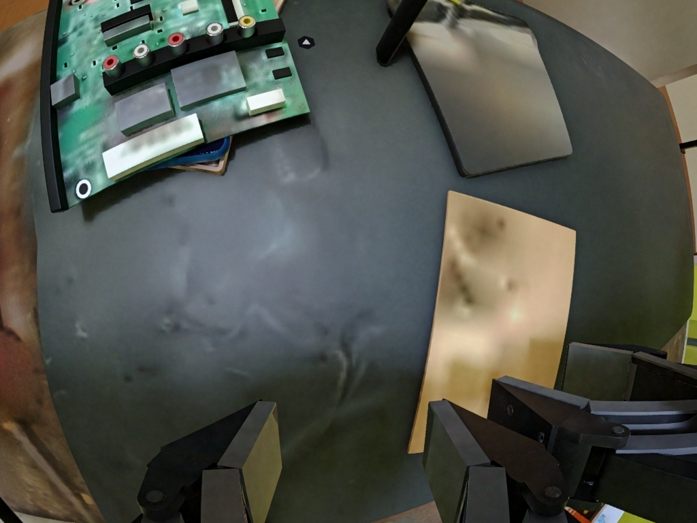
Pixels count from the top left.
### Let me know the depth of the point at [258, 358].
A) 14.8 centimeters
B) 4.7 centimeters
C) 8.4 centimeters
A

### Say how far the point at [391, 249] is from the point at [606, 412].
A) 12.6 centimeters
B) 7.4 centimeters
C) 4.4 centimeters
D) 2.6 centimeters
A

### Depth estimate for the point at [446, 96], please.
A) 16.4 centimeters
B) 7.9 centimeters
A

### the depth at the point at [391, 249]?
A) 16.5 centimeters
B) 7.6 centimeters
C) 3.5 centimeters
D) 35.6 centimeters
A

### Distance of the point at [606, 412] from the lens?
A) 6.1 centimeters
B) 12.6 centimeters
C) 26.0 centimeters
A

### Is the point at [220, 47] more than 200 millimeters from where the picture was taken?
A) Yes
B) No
B

